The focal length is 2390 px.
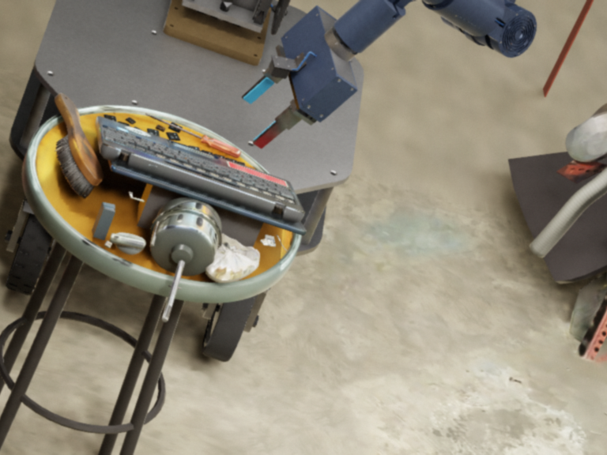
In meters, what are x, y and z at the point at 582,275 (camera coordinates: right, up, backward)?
(0.513, -0.088, -4.404)

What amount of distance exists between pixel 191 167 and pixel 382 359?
1.04 meters

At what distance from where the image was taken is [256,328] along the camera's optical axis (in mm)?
4112

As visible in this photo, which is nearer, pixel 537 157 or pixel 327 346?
pixel 327 346

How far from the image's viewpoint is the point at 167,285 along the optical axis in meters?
3.15

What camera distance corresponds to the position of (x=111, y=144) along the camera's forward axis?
3164 mm

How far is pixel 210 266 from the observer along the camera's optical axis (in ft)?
10.36

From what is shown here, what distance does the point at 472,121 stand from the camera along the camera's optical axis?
194.49 inches

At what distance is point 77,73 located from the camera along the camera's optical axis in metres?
3.77

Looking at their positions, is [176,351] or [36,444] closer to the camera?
[36,444]

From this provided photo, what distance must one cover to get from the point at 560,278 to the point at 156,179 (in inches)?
56.64

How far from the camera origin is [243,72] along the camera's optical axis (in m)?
3.95

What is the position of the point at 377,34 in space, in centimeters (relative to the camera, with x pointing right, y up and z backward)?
(10.2, 26.6, -328.8)

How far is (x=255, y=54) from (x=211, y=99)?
169mm

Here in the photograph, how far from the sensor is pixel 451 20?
337.9cm

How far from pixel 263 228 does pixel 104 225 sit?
27.4 cm
